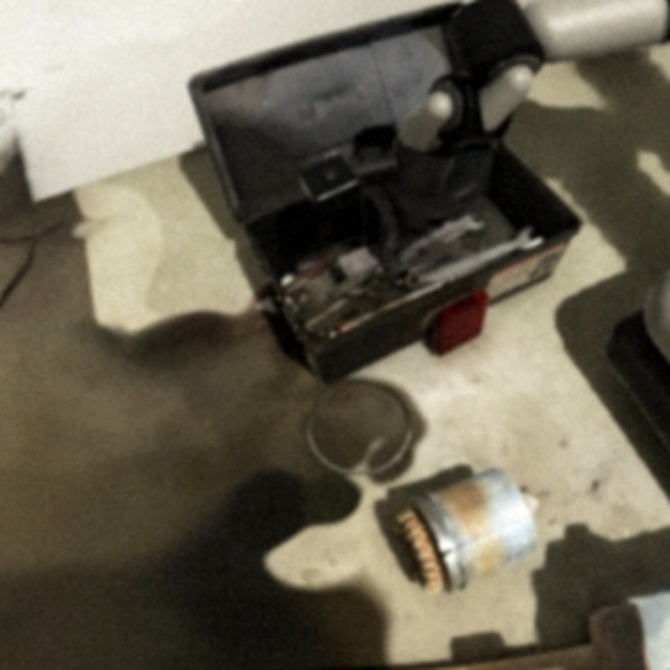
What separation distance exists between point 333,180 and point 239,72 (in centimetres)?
23.6

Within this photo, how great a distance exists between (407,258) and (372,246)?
0.198ft

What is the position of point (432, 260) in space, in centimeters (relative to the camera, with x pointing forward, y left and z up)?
(66.5, -10.9, 8.3)

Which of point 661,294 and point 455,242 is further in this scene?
point 455,242

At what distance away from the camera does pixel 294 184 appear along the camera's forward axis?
70.8cm

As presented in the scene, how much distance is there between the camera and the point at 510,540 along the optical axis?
0.466m

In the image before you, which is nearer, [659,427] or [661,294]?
[661,294]

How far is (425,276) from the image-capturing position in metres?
0.661

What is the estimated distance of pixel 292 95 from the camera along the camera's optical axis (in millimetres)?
656

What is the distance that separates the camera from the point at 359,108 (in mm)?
690

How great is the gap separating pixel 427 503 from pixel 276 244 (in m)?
0.334

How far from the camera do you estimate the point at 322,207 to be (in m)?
0.494

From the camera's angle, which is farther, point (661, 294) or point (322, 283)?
point (322, 283)

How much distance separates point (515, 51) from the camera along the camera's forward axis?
385 mm

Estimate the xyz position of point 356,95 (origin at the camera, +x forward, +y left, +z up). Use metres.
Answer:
(0.681, -0.023, 0.284)

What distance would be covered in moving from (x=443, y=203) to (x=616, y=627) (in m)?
0.415

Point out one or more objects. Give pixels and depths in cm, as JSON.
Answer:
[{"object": "rusty metal cylinder", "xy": [453, 526], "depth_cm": 46.4}, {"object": "hammer", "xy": [613, 632], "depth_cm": 44.6}]

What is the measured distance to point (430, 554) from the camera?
46.0 centimetres
